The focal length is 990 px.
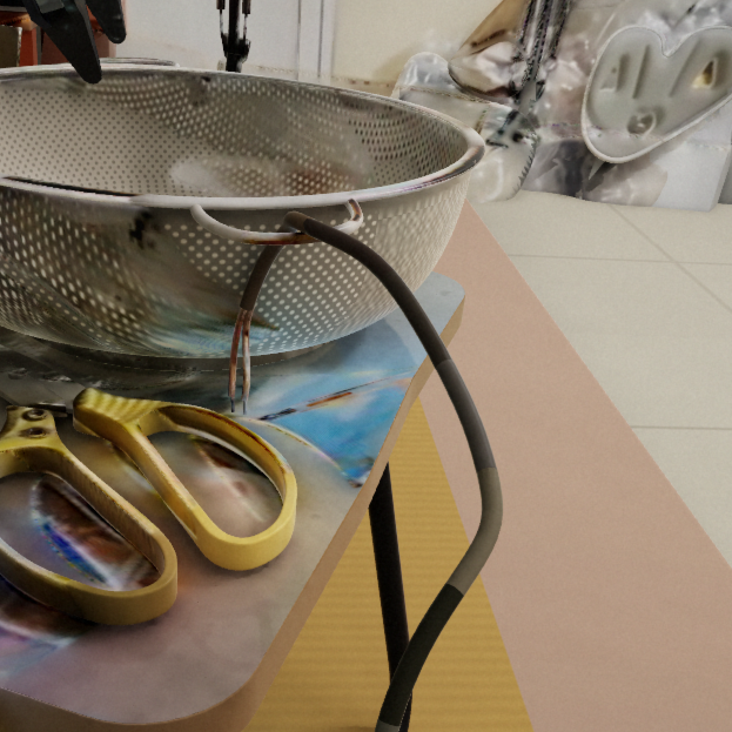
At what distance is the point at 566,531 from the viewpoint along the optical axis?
2.978 feet

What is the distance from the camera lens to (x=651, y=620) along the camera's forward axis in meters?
0.80

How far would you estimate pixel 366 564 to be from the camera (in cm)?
83.6

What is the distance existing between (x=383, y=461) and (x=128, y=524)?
0.12 meters

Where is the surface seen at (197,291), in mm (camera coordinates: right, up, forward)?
(-63, 28, 374)

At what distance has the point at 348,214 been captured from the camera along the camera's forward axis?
380mm

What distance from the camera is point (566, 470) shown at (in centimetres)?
100.7

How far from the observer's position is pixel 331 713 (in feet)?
2.24

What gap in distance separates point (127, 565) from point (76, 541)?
0.071ft

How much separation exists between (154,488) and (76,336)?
84mm

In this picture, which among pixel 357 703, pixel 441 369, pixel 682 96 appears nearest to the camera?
pixel 441 369

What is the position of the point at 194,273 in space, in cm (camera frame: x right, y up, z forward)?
(-6.4, 3.5, 36.8)

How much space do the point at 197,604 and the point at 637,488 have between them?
2.494 ft

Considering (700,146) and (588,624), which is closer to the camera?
(588,624)

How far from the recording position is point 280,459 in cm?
35.4

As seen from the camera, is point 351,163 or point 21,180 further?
point 351,163

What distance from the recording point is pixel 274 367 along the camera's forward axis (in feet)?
1.48

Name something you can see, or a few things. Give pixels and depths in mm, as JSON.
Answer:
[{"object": "yellow scissors", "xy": [33, 418], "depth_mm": 365}, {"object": "black cable", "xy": [429, 620], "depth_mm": 248}, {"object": "black stand", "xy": [234, 56], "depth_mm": 807}]
